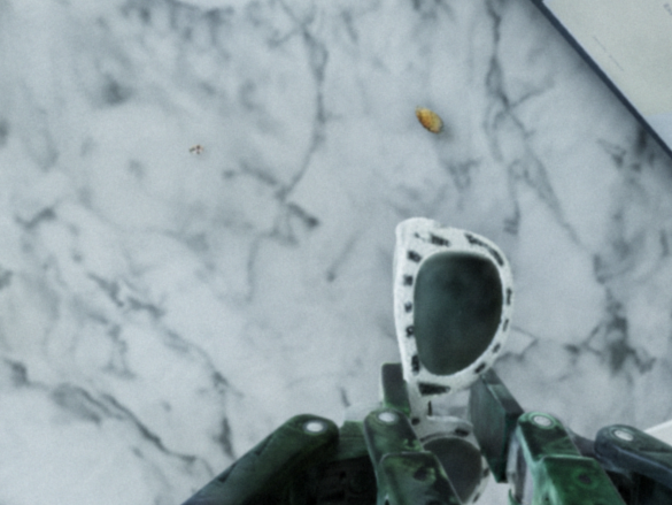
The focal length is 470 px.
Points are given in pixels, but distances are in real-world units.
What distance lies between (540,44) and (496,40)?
0.061 ft

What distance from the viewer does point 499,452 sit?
12.7cm

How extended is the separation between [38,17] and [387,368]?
7.48 inches

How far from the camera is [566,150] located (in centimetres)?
20.0

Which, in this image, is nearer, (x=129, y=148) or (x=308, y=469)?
(x=308, y=469)

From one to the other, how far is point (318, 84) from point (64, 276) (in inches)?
5.39

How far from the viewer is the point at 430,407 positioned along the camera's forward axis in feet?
0.535

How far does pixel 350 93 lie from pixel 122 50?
9.2 cm

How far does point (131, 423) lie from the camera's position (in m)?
0.223

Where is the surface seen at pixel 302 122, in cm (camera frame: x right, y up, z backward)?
(-1.3, 5.4, -20.0)

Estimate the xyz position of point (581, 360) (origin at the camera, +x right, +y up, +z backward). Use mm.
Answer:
(119, -52, -214)

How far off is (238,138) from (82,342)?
115 millimetres

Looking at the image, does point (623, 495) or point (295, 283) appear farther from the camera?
point (295, 283)

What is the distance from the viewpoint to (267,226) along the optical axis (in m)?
0.207

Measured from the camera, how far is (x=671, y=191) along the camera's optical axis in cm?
20.2

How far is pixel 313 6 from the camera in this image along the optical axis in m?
0.194

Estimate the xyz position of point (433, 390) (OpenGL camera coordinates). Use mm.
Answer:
(31, -44, -146)

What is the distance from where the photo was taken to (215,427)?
0.222 metres

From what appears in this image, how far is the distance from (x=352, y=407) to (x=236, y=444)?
0.116 meters

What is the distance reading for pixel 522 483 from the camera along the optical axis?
11.5 centimetres
